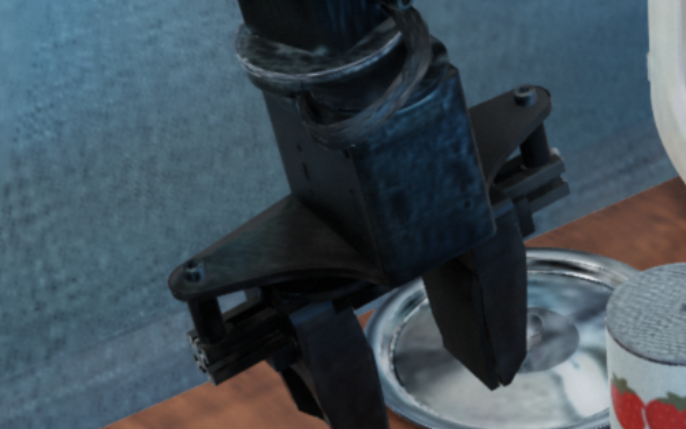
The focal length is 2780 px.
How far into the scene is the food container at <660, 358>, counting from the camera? It's 732 millimeters away.
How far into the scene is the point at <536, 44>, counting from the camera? It's 1020 millimeters away.
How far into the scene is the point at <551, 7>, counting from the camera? It's 1019 millimeters away.
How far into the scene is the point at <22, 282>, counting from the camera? It's 936 millimeters away.
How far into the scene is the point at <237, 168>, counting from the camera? It's 968 millimeters away.
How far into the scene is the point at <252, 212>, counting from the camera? It's 976 millimeters away.
